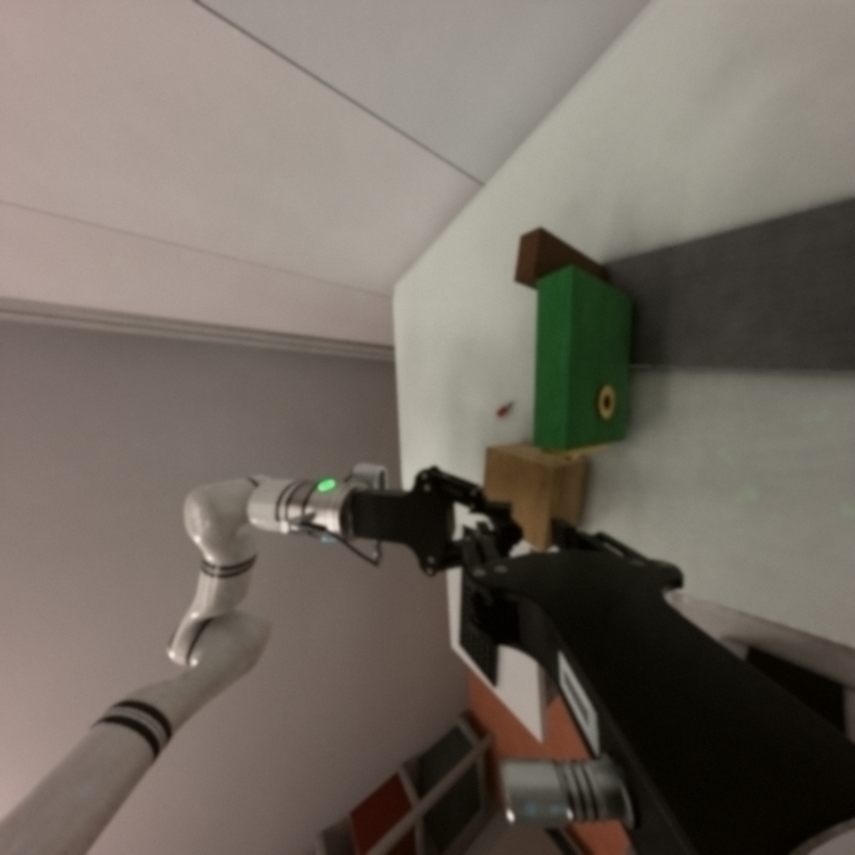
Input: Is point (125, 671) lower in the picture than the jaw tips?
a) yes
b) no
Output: a
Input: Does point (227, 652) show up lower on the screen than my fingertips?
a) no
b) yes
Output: b
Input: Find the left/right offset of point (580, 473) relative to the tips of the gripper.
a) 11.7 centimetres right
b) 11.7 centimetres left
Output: a
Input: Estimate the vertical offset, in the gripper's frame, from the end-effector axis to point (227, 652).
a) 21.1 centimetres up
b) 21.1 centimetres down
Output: b
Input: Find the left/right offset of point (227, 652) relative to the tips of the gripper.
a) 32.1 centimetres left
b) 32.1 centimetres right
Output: a
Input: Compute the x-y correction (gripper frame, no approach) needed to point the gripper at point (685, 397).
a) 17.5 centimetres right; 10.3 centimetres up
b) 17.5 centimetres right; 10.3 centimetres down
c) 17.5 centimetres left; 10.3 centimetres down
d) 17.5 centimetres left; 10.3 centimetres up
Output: a
